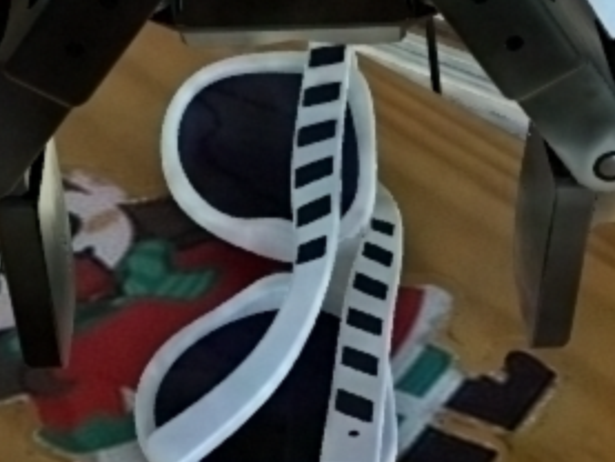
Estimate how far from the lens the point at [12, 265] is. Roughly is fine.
22 cm.
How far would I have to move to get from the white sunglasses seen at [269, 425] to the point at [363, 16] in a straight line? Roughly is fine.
8 cm.
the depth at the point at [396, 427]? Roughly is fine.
24 cm.
